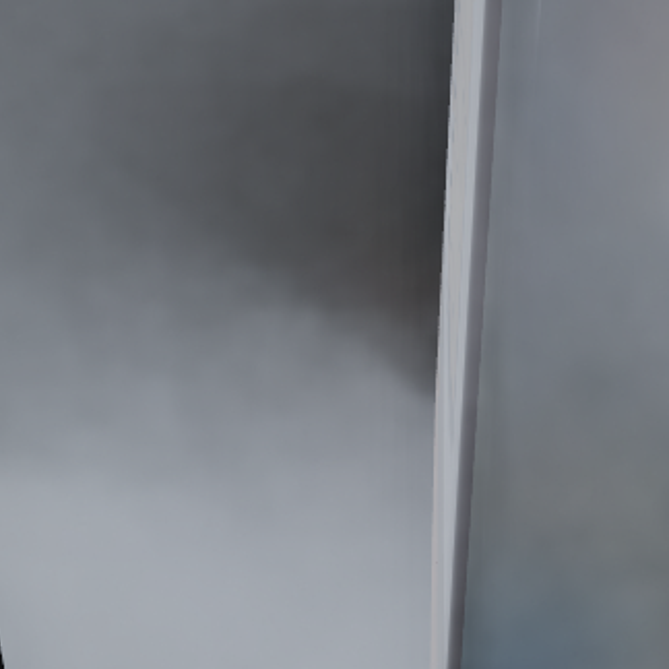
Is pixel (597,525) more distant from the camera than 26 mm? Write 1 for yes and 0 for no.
1
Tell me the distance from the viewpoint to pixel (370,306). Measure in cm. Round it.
Looks like 12 cm.
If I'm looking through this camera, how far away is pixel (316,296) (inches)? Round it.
About 5 in.
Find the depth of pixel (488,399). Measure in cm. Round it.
It's 6 cm away.
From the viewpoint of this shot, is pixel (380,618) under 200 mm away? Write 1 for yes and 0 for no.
1
